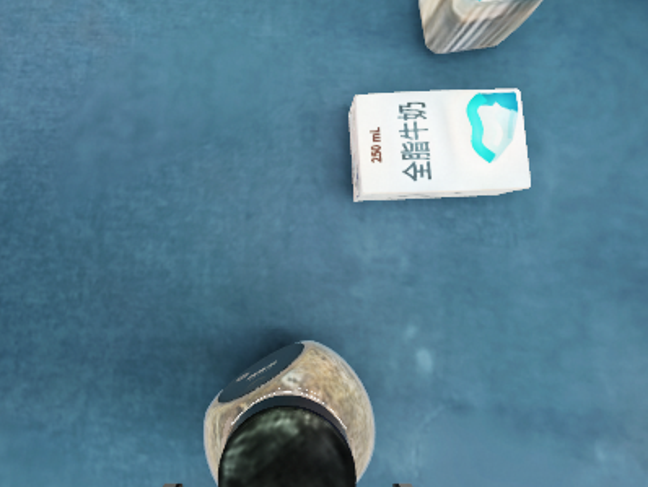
Quick sanity check: the white milk carton seen at <429, 150> more than 600 mm out from the camera?
no

Looking at this photo, what's the depth of the spot at pixel <523, 300>?
The camera is 300 mm from the spot at pixel <523, 300>.

The spot at pixel <35, 105> — depth?
About 275 mm.

Quick one: depth of the spot at pixel <173, 74>?
That's 282 mm.

How far does the camera sit from the spot at pixel <261, 188>?
It's 287 mm away.

What depth does the camera see the spot at pixel <176, 434> at?
It's 285 mm away.

Say whether the spot at pixel <394, 4> is located less than 200 mm from the camera that shot this.
no

